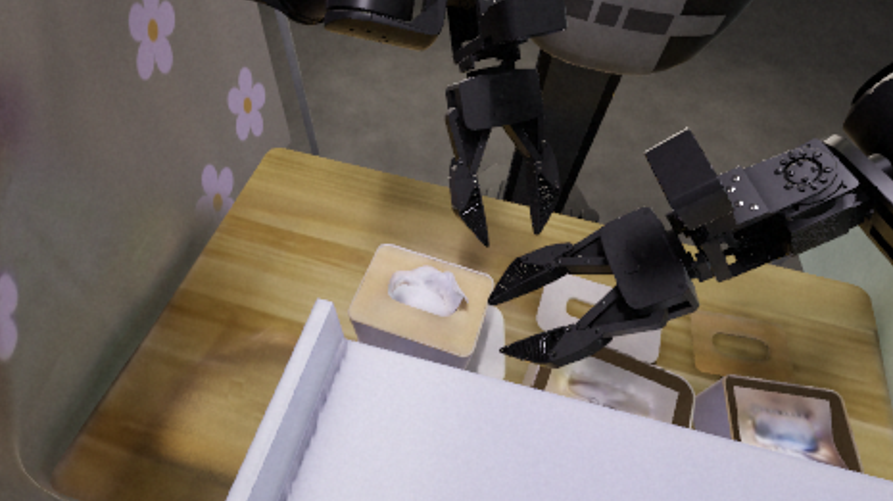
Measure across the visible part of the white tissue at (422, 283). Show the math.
Physical size ≈ 8.8 cm
Edges: (391, 275), (466, 296)
Size in the image = √((466 - 391)² + (296 - 275)²) = 78 px
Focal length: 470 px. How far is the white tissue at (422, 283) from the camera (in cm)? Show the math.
Depth = focal length × physical size / size in the image = 470 × 8.8 / 78 = 53.0 cm
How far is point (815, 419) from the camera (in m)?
0.554
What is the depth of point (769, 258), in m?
0.379
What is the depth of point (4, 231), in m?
0.446
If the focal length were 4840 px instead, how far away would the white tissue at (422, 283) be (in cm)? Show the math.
Depth = focal length × physical size / size in the image = 4840 × 8.8 / 78 = 546.1 cm
